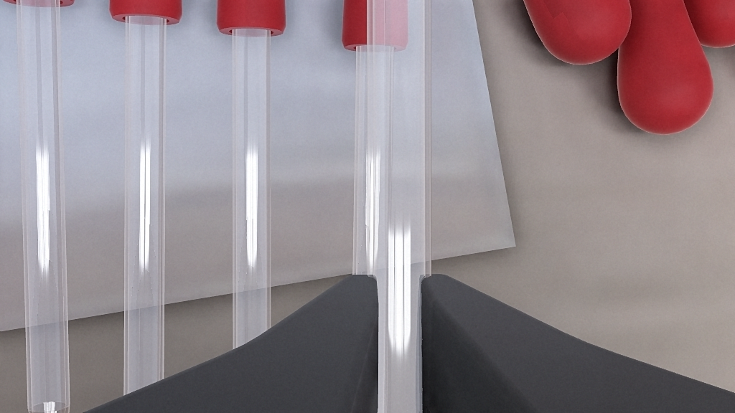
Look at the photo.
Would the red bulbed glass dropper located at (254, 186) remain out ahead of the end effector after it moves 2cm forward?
yes
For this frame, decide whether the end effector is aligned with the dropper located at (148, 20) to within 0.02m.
no
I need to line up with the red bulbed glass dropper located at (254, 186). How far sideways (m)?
My estimate is 0.020m left.
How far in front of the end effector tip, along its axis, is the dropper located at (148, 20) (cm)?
5.3cm ahead.
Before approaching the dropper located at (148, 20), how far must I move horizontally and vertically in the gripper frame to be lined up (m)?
It's 0.035m left and 0.021m up in the gripper's frame.
